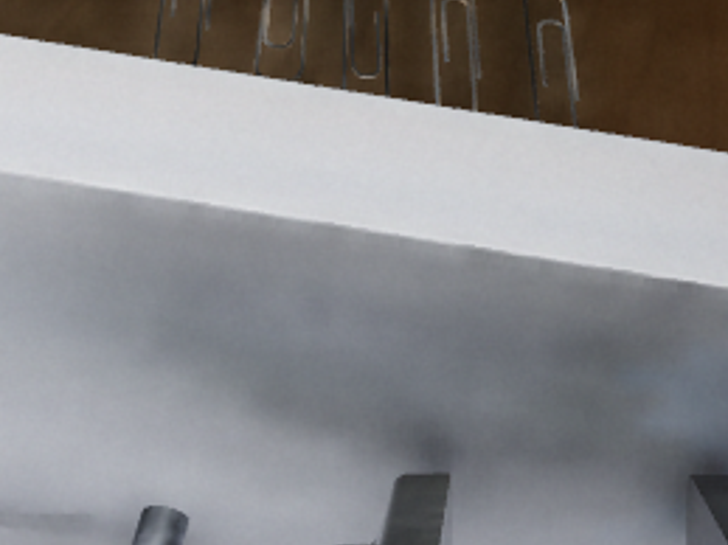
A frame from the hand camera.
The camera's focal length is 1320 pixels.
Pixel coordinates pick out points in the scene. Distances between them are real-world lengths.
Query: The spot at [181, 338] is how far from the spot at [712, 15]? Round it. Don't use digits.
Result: eight inches
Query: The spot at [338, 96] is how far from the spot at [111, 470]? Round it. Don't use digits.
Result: three inches
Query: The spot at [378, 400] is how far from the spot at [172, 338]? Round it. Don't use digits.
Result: one inch
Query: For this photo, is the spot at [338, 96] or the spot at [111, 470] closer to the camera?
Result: the spot at [338, 96]
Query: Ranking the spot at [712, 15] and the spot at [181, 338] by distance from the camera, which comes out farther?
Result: the spot at [712, 15]
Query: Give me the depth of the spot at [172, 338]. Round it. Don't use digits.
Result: six inches
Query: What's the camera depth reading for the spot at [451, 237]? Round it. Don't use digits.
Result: five inches
